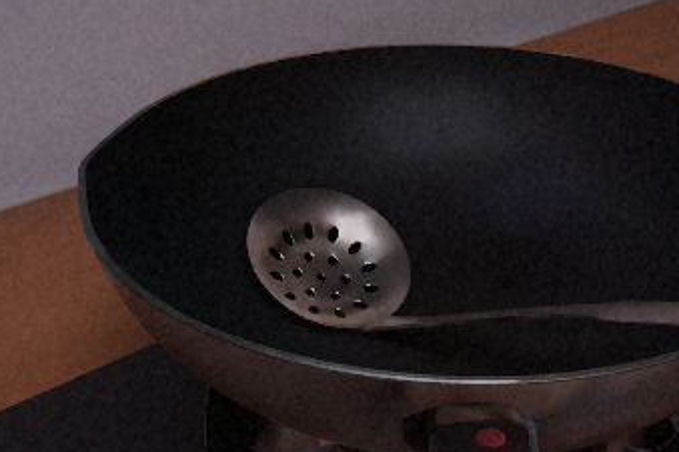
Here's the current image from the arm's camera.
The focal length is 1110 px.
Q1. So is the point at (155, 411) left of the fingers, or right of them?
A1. Left, as far as I can tell.

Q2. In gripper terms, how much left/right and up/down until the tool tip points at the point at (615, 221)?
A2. Approximately 7.6 centimetres right and 1.9 centimetres up.

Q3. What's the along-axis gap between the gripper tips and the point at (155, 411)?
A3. Roughly 27.9 centimetres.

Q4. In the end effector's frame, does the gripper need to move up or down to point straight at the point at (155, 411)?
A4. Move down.

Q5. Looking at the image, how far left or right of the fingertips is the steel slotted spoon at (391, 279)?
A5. About 2.8 centimetres left.

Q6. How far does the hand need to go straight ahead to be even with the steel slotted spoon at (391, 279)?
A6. Approx. 26.7 centimetres.

